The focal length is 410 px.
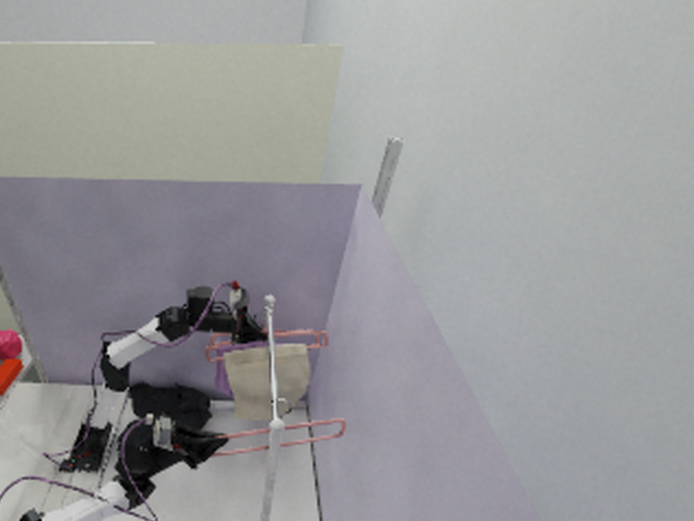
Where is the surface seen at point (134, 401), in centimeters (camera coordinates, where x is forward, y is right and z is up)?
(133.5, -79.3, -52.5)

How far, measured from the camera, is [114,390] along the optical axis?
3.217ft

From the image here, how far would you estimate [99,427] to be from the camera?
104.1 centimetres

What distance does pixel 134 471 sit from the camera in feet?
2.271

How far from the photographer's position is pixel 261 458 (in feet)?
4.192

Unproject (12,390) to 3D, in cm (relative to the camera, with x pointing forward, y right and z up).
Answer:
(122.0, -128.9, -47.6)

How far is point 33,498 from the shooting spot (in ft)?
2.964

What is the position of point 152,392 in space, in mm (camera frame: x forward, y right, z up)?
(1395, -745, -505)

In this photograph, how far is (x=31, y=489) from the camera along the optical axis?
3.031 feet

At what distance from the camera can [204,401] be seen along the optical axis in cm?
136.5

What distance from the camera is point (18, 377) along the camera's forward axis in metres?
1.298

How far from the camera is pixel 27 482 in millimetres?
936
